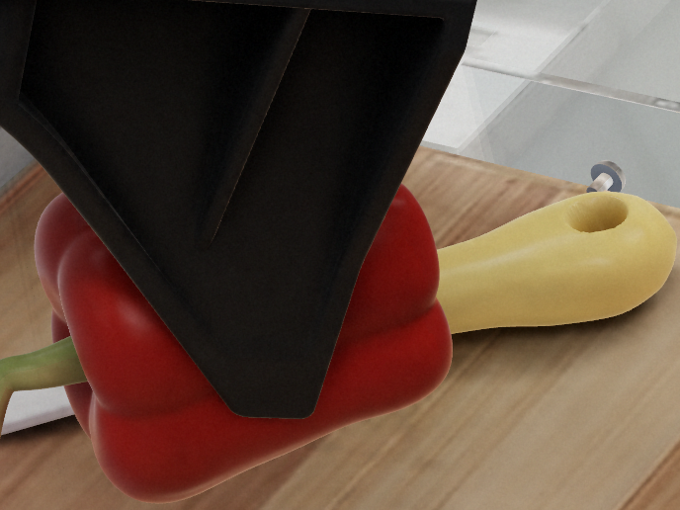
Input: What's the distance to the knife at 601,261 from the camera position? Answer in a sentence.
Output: The camera is 27.1 inches from the knife at 601,261.
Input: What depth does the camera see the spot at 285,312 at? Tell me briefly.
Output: 22.0 inches from the camera.
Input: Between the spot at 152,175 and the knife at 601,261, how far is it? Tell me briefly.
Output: roughly 6.5 inches
